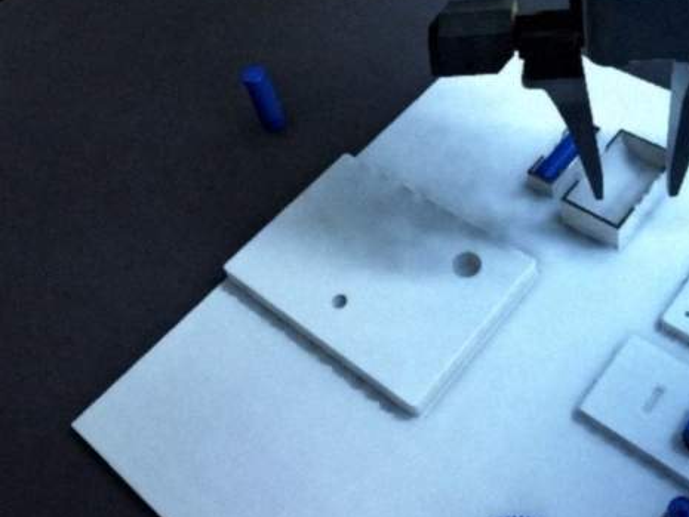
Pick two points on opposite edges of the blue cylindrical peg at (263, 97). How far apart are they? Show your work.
Physical span ~ 5.0 cm
Edges: (250, 66), (277, 131)
Apparent span = sqrt((277 - 250)**2 + (131 - 66)**2) = 70 px
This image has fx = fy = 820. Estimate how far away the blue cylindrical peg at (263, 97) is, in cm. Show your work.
Depth = focal length * physical span / apparent span = 820 * 5.0 / 70 = 58.6 cm
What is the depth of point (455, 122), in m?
0.550
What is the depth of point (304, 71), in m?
0.612
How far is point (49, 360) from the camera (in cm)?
47.4
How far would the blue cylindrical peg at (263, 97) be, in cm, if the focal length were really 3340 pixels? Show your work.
Depth = focal length * physical span / apparent span = 3340 * 5.0 / 70 = 238.6 cm
